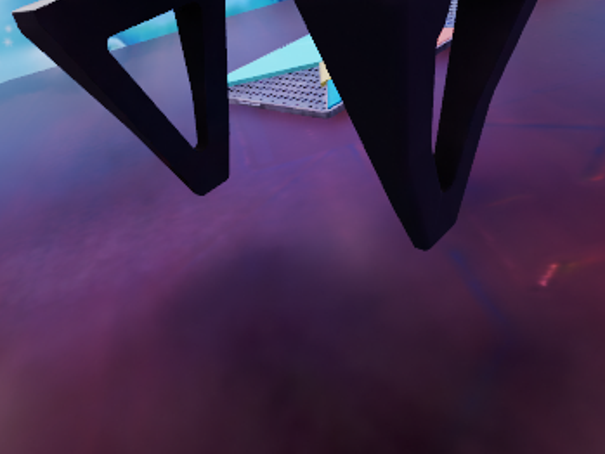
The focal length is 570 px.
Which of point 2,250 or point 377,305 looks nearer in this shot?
point 377,305

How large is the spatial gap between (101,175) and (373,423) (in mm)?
248

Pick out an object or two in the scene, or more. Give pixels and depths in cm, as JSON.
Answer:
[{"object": "large light blue triangle", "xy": [305, 47], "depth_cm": 46.1}, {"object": "perforated tray", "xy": [241, 94], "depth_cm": 40.8}]

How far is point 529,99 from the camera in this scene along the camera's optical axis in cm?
29.7

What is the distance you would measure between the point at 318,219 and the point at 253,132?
120 millimetres

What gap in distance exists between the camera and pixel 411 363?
165mm

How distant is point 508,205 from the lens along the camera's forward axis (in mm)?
222

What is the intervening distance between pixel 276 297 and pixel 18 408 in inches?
3.65

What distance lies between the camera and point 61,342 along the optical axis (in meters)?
0.21

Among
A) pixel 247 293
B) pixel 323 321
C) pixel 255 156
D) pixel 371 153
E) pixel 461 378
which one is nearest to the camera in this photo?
pixel 371 153

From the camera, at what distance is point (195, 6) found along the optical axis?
0.18 metres

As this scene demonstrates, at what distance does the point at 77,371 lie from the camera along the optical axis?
0.624 ft

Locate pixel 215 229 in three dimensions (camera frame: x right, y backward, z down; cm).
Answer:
(-3.9, -25.3, 0.1)

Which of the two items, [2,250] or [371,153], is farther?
[2,250]

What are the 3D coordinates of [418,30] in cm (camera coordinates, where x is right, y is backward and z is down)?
(1.7, -8.8, -3.0)

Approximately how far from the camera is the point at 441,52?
0.39 meters

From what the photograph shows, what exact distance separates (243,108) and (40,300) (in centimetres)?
20.1

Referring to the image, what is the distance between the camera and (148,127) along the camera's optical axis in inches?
6.90
